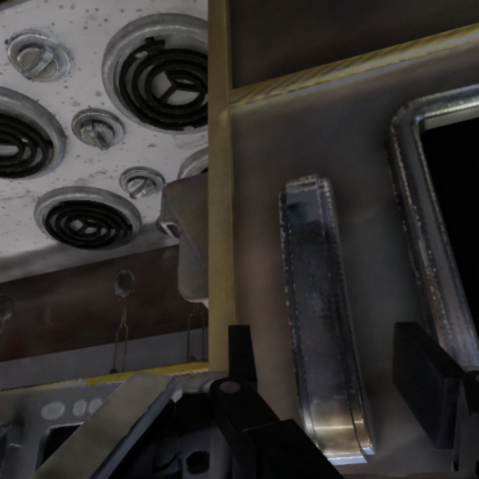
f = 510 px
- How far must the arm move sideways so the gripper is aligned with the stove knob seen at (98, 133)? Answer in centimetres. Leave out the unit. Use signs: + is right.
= -15.7
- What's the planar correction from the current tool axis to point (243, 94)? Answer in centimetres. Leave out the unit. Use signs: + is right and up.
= -2.0, 8.2
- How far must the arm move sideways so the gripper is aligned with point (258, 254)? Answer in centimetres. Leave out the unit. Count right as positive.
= -1.6
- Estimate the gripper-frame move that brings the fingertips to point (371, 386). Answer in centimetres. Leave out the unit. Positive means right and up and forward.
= 2.1, -2.1, 0.9
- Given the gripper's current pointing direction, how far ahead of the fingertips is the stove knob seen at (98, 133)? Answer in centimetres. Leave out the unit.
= 38.3
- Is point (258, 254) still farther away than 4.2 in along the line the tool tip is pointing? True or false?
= False.
